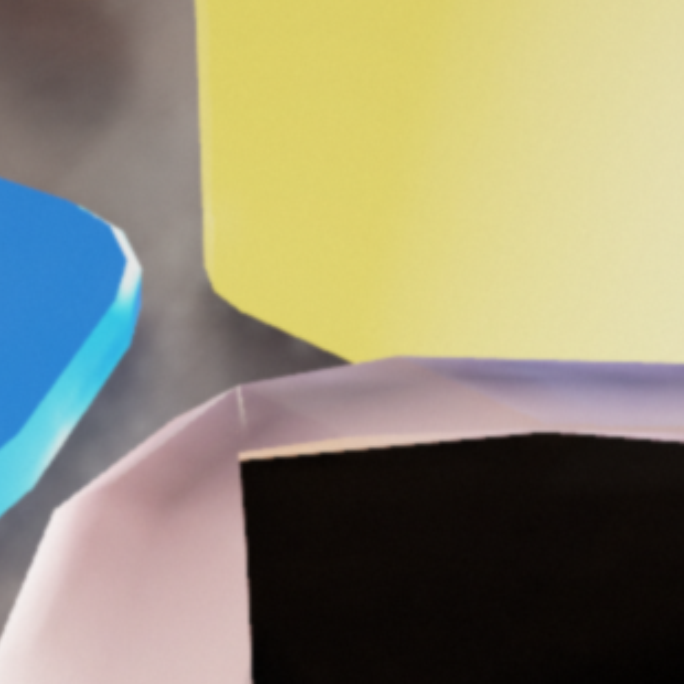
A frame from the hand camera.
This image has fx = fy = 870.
### Give me the range from the camera to the point at (559, 581).
The camera is 8.7 centimetres from the point at (559, 581).

### please estimate depth for the point at (281, 596)
The camera is 8.6 centimetres from the point at (281, 596).

### From this vantage point, how far off is the point at (234, 398)?
7.3 centimetres, roughly.

### Compare the depth of the point at (486, 413) and the point at (656, 20). Which is farther?
Looks like the point at (656, 20).

### Along the viewing direction, how far away is the point at (612, 115)?
Roughly 16.9 centimetres.

### The point at (122, 250) is how far from the camera?
Maybe 23.3 centimetres.

